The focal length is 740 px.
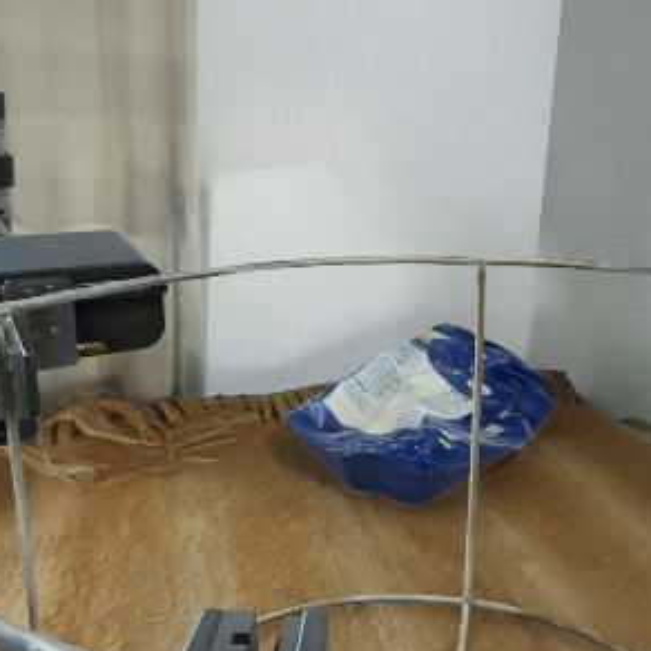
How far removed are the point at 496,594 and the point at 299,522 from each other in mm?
148

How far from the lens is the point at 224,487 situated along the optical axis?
0.58 metres

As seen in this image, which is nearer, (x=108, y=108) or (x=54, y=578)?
(x=54, y=578)

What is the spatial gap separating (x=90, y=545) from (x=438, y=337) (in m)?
0.37

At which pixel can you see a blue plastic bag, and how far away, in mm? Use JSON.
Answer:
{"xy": [355, 420], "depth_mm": 632}

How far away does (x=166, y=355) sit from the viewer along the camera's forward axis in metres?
0.72

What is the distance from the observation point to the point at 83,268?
0.34 meters

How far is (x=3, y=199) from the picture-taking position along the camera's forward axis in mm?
504

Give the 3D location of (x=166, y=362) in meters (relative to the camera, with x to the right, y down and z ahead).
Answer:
(-0.147, 0.034, 0.726)

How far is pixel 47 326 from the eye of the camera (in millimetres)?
327

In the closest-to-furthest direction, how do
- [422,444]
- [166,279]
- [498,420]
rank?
[166,279] < [422,444] < [498,420]

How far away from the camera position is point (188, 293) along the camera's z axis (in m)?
0.75

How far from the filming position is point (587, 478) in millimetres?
589

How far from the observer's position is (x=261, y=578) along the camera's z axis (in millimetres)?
464

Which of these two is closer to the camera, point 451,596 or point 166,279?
point 166,279

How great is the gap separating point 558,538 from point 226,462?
10.49 inches

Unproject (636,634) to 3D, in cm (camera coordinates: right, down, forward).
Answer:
(17.9, 17.6, 40.8)

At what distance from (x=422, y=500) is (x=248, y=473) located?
0.14m
